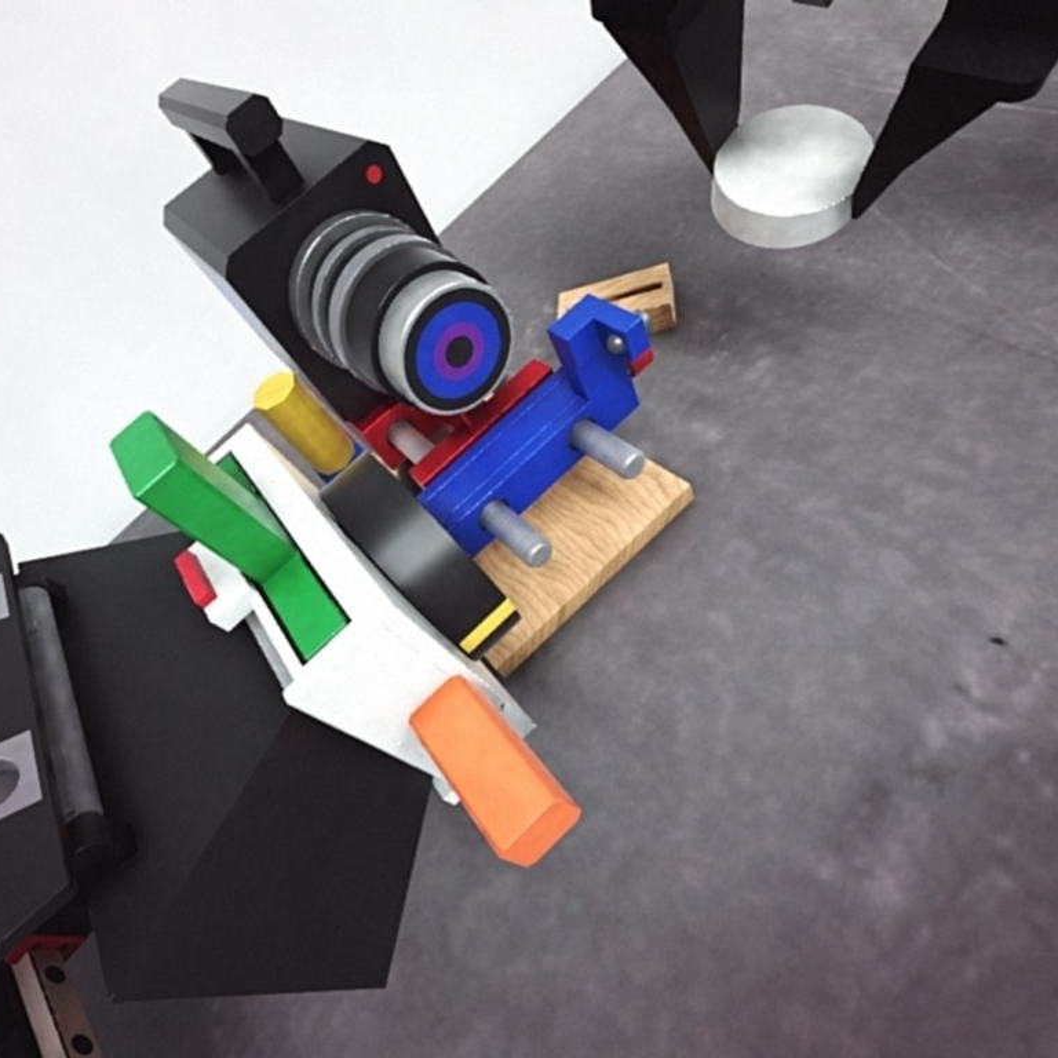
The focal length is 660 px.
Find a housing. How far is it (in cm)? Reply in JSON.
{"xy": [441, 711], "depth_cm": 14.4}
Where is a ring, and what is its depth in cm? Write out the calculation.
Position in the image: (451, 595)
Edges: (340, 473), (498, 641)
Size in the image = sqrt((498 - 340)^2 + (641 - 473)^2) = 231 px
True size: about 5.7 cm
Depth = focal length * true size / size in the image = 660 * 5.7 / 231 = 16.3 cm
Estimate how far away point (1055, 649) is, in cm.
24.2
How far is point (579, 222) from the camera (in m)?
0.523
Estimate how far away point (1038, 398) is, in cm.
29.6
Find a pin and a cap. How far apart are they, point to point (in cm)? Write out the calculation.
Pin: pixel (288, 397), depth: about 18.6 cm
Cap: pixel (773, 189), depth: about 24.0 cm
Offset across the image: about 18.1 cm
Depth offset = 24.0 - 18.6 = 5.4 cm
Distance = sqrt(offset across the image^2 + depth offset^2) = sqrt(18.1^2 + 5.4^2) = 18.9 cm
